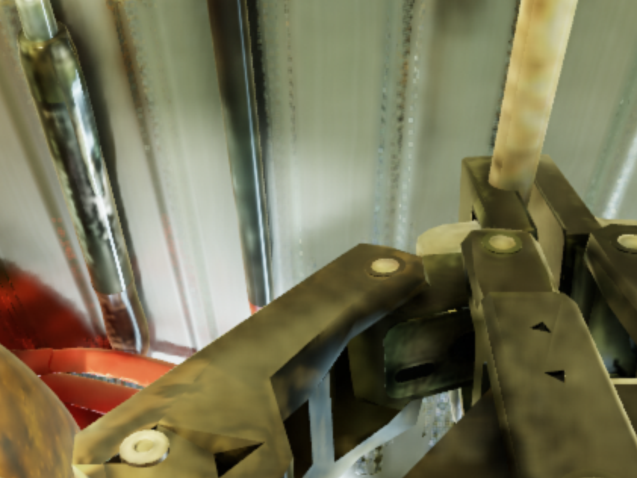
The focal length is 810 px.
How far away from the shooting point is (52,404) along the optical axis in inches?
8.22

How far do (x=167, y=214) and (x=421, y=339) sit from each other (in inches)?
4.40

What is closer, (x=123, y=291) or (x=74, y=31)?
(x=74, y=31)

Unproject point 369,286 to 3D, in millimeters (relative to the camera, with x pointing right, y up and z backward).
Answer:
(7, -7, -114)

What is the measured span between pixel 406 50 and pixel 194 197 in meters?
0.069

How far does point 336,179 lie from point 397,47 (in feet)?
0.142

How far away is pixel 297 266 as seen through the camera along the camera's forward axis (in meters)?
0.235

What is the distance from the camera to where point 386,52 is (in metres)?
0.178

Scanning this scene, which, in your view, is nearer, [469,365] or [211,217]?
[469,365]

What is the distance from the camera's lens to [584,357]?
0.089m

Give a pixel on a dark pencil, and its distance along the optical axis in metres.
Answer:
(247, 207), 0.204 metres

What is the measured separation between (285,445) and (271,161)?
12.3 centimetres

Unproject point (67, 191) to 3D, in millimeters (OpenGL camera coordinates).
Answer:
(-61, 11, -193)

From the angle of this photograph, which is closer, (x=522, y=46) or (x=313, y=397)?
(x=313, y=397)

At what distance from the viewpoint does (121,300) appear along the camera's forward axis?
0.227 m

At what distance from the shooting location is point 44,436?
0.198 m

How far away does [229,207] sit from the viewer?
0.704 ft

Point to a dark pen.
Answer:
(44, 58)

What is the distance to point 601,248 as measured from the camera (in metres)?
0.121
